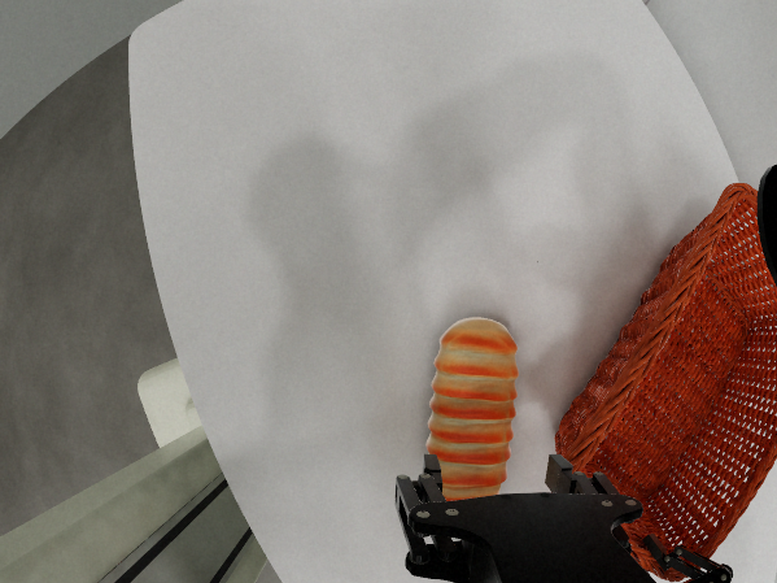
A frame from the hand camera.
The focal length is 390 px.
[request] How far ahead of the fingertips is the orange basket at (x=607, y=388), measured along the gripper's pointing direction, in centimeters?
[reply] 5.9 cm.
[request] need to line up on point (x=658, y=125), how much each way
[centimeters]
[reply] 20.8 cm to the right, 27.0 cm up.
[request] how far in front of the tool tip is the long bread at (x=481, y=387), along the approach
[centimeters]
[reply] 7.4 cm.
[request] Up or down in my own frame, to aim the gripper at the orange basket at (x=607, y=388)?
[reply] Up.
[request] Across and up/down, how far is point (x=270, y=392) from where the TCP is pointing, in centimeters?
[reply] 15.6 cm to the left, 1.6 cm up.
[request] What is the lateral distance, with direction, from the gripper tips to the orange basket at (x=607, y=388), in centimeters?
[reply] 9.6 cm to the right.
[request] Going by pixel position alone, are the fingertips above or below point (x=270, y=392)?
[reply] Below.
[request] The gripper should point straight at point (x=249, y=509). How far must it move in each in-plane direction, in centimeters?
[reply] 18.6 cm to the left, 9.5 cm down.
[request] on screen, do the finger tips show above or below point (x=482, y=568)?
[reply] Above.
